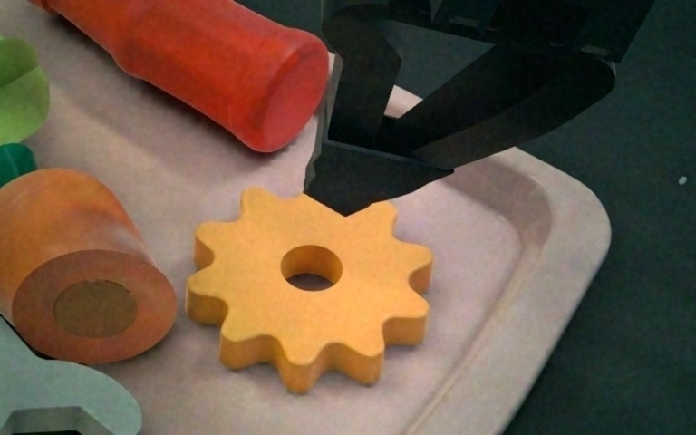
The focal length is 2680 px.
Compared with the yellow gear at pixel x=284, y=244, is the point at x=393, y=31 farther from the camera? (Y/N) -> N
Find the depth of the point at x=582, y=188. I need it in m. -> 0.604
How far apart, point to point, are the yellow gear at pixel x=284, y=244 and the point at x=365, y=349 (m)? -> 0.034
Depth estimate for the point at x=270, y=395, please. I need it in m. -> 0.569
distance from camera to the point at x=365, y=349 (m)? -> 0.566
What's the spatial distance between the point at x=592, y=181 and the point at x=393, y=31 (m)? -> 0.157
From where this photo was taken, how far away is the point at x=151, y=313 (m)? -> 0.564
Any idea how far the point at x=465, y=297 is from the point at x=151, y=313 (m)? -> 0.073
